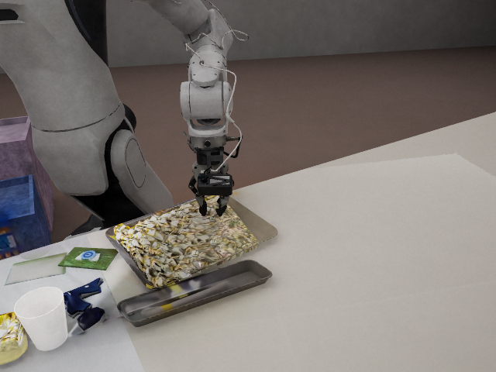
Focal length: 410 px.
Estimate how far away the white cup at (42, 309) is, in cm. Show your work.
True size ≈ 9.7 cm
Edge pixels: (32, 290), (60, 345)
Size in pixels = √((60 - 32)² + (345 - 290)²) = 62 px
Depth = focal length · true size / size in pixels = 410 · 9.7 / 62 = 64.1 cm
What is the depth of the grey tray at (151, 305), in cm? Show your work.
True size ≈ 26.8 cm
Edge pixels: (122, 316), (266, 268)
Size in pixels = √((266 - 122)² + (316 - 268)²) = 152 px
Depth = focal length · true size / size in pixels = 410 · 26.8 / 152 = 72.3 cm
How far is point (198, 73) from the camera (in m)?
0.816
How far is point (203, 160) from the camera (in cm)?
85.9
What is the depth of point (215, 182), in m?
0.786
